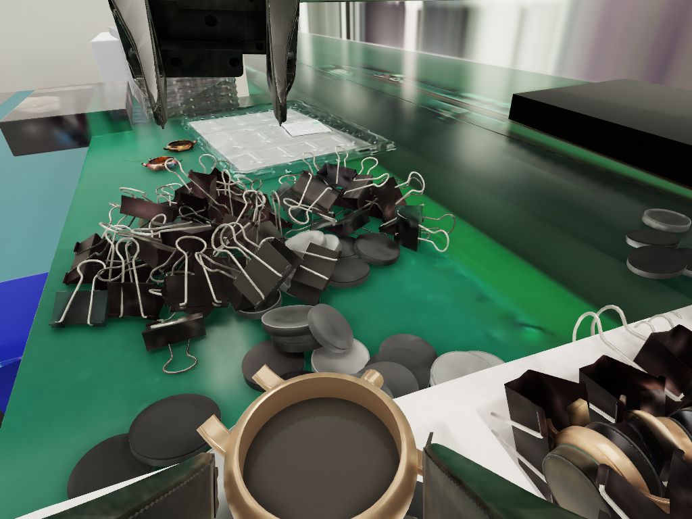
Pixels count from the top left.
From the camera's viewpoint, the farther of the disc at 297,320 and the spot at pixel 385,477 is the disc at 297,320.
When the spot at pixel 332,313 and the spot at pixel 95,257 are compared by distance to the camera, the closer is the spot at pixel 332,313.
As the crow flies, the disc at 297,320 to the spot at pixel 278,386 is 17.6 cm.
The distance from the camera to the spot at pixel 278,386 comes out to 9.9 cm.
